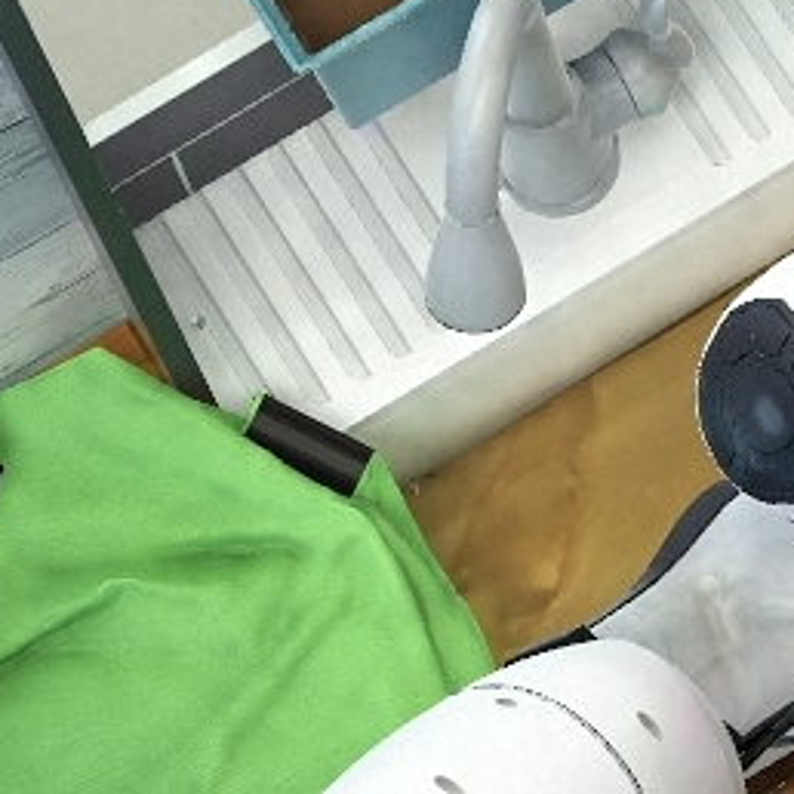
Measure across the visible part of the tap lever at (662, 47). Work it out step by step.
Real span: about 3.1 cm
Opposite edges: (619, 72), (689, 33)
Span in pixels = sqrt((689 - 619)^2 + (72 - 33)^2) = 80 px
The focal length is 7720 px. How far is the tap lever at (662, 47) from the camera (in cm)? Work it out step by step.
Depth = focal length * real span / span in pixels = 7720 * 3.1 / 80 = 299.1 cm
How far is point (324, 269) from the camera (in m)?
3.018
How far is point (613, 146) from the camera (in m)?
3.014
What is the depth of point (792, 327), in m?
2.676
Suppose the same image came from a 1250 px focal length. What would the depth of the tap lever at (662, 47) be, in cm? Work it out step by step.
Depth = focal length * real span / span in pixels = 1250 * 3.1 / 80 = 48.4 cm
